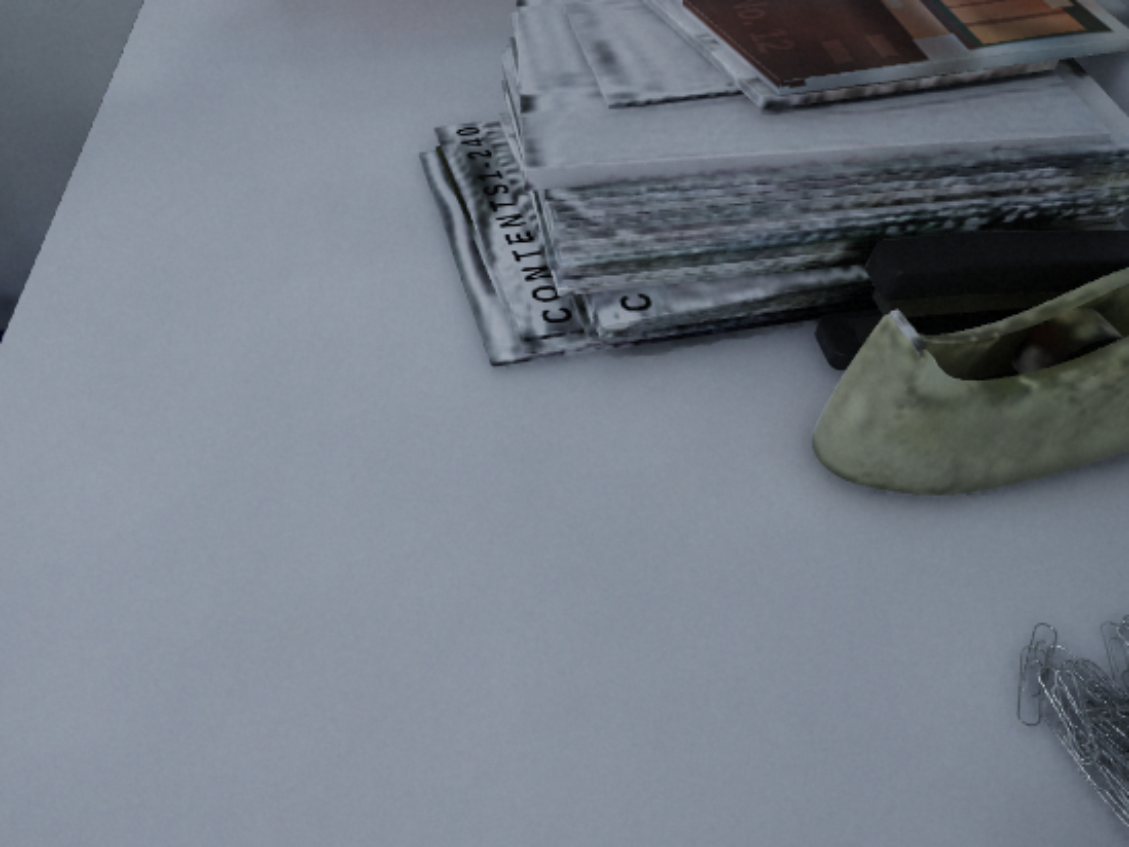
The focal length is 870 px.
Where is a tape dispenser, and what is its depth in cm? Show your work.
Pixel: (930, 420)
Opposite edges: (1039, 304), (1072, 468)
Apparent span = sqrt((1072 - 1039)^2 + (468 - 304)^2) = 167 px
Physical span ≈ 7.3 cm
Depth = focal length * physical span / apparent span = 870 * 7.3 / 167 = 38.0 cm
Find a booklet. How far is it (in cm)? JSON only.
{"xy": [979, 13], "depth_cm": 44.5}
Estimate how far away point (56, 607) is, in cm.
36.5
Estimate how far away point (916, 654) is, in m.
0.33
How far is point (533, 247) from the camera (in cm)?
48.5
